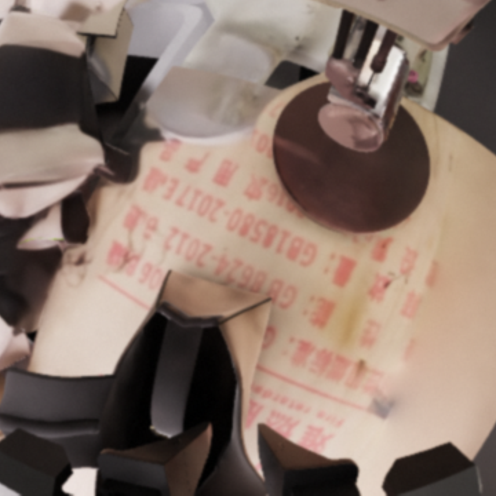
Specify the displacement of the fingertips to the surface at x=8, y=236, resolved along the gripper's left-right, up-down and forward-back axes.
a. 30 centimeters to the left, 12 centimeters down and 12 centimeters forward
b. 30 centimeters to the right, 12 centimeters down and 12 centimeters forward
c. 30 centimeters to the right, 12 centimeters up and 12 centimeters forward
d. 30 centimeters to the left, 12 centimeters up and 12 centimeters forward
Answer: d
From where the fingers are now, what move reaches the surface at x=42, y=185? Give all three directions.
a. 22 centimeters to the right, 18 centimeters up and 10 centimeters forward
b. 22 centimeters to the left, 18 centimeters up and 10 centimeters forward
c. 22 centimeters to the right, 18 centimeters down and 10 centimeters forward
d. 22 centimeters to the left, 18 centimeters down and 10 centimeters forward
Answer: b
